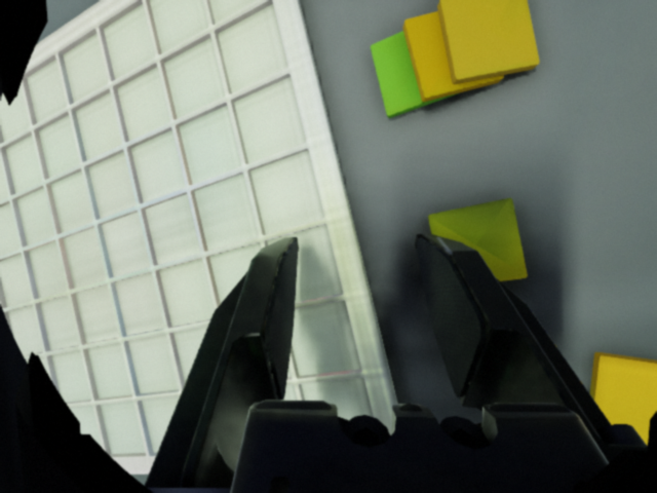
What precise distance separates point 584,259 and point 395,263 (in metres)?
0.06

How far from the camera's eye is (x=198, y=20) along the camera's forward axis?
0.13 meters

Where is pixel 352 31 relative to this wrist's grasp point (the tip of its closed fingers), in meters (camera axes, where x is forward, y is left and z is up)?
(0.004, 0.002, 0.081)

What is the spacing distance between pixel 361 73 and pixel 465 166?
0.05 meters

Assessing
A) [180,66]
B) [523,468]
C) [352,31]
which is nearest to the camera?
[523,468]

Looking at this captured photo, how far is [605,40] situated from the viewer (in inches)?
3.69

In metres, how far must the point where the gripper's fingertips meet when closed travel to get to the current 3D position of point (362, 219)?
0.01

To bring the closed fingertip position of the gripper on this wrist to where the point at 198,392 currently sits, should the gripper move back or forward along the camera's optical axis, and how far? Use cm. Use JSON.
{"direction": "back", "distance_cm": 5.5}

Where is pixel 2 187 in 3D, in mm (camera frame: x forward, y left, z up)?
(179, 190, 34)

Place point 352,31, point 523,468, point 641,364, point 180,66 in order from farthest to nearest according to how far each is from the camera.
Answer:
point 180,66 > point 352,31 > point 641,364 > point 523,468

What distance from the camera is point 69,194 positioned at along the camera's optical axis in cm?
16.3

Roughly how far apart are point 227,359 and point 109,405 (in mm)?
158

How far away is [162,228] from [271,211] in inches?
2.28

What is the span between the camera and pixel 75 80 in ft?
0.52

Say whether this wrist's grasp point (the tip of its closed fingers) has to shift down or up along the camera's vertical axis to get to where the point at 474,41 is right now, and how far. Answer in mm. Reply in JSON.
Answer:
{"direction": "up", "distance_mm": 63}

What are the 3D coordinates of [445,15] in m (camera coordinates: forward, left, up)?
(0.096, -0.036, 0.072)

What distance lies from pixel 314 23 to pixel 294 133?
43 millimetres

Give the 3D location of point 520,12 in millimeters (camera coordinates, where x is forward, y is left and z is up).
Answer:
(96, -60, 73)

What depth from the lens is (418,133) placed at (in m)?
0.11

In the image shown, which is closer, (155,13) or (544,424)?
(544,424)

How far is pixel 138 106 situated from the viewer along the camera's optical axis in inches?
5.73

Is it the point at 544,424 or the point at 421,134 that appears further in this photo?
the point at 421,134

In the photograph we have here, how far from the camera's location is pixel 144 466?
0.15m

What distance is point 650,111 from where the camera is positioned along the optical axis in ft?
0.30

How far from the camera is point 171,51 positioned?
0.443 feet

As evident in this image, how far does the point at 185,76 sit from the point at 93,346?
0.14m
